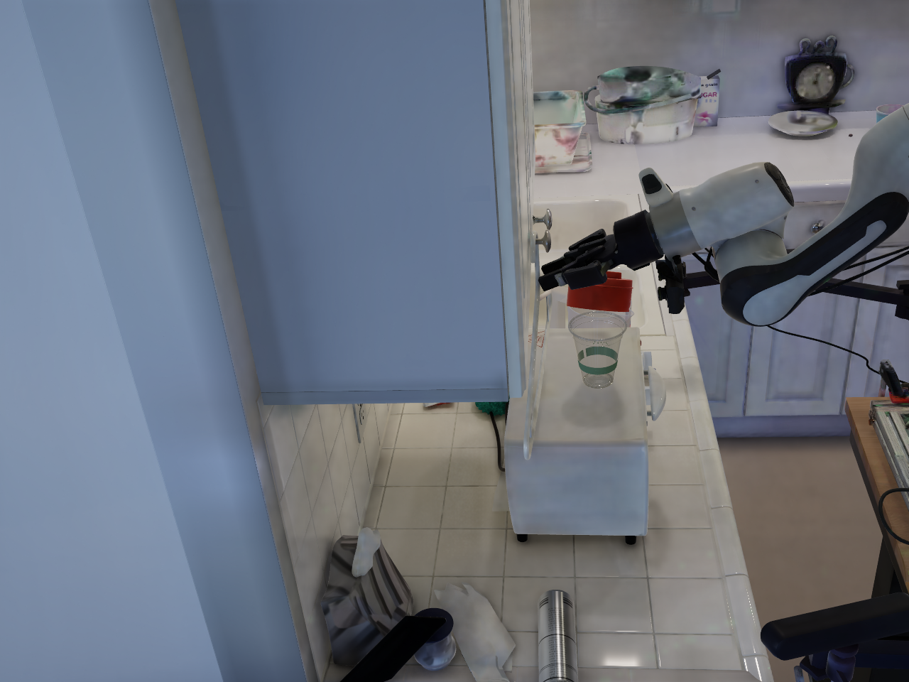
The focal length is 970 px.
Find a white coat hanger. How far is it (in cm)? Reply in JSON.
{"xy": [528, 437], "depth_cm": 129.8}
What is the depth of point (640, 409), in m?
1.525
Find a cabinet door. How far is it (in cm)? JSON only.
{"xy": [514, 160], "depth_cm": 96.1}
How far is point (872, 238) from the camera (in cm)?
122.7
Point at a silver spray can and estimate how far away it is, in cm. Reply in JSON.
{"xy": [555, 645], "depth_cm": 132.7}
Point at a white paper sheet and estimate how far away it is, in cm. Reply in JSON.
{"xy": [474, 639], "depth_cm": 137.8}
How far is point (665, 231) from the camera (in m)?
1.305
